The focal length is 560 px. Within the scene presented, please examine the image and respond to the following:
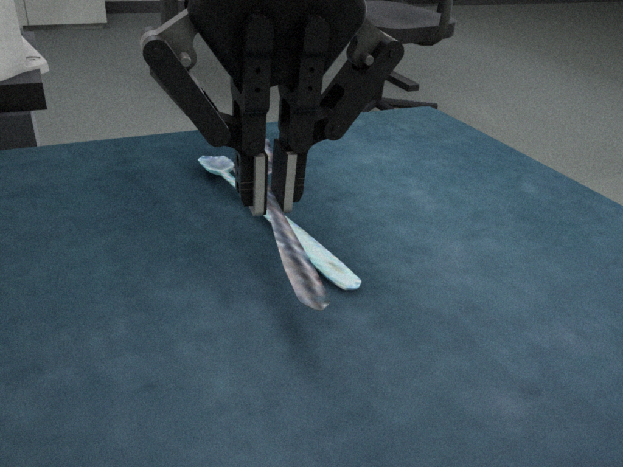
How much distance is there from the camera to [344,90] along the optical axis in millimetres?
301

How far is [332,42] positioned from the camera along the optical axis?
0.266 m

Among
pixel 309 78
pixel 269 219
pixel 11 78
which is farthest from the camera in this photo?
pixel 11 78

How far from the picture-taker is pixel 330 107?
305mm

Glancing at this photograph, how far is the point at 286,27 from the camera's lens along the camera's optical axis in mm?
255

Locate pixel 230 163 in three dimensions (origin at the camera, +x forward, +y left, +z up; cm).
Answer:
(46.0, 6.7, 5.7)

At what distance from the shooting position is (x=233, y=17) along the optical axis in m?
0.245

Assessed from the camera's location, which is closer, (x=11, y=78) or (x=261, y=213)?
(x=261, y=213)

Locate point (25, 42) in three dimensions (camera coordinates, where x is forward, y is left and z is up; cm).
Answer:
(63.6, 32.6, 21.8)

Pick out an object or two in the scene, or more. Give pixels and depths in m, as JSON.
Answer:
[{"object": "silver fork", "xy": [295, 262], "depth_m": 0.273}]

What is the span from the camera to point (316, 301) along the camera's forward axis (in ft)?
0.828

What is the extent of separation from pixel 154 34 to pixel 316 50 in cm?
7.2

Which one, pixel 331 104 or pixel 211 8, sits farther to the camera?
pixel 331 104

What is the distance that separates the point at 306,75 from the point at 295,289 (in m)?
0.101

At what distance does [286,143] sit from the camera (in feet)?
0.959

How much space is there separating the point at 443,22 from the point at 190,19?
197.1 cm

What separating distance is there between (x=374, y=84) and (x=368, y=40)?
0.071 ft

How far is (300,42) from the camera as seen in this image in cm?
25.7
